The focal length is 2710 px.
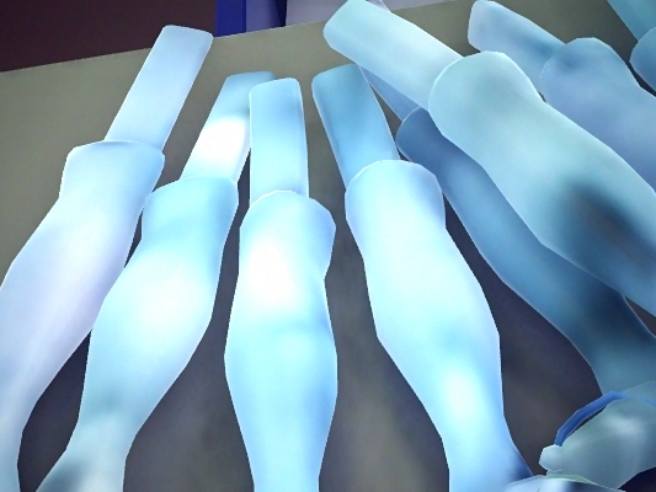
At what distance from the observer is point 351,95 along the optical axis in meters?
0.934

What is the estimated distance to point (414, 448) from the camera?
83.1 cm

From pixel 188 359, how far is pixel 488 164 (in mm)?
113

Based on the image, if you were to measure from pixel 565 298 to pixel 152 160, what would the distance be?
0.533ft

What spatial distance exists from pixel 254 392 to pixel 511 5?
9.67 inches

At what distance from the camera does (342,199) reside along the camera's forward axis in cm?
93.0

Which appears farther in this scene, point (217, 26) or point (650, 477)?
point (217, 26)

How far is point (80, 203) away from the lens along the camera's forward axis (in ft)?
2.949

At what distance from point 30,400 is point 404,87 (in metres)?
0.163

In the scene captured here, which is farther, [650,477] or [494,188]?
[494,188]

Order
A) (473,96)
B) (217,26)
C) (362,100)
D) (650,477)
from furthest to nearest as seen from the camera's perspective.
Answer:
(217,26) > (362,100) > (473,96) > (650,477)

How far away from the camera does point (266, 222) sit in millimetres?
872

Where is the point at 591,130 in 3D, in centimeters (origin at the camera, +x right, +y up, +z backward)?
(8.7, 3.8, -89.1)

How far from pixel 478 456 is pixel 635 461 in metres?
0.046

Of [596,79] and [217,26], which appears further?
[217,26]

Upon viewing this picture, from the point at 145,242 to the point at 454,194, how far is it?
10.2 centimetres

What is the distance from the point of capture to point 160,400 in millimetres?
864

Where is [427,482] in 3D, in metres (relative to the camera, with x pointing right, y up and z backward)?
(0.030, -0.072, -0.818)

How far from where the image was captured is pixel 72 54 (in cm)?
253.2

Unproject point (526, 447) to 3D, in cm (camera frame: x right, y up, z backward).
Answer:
(6.0, -6.1, -82.4)

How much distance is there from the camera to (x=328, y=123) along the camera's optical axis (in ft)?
3.055

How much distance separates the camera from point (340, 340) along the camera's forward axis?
34.42 inches

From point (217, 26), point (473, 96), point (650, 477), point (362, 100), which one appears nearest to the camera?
point (650, 477)
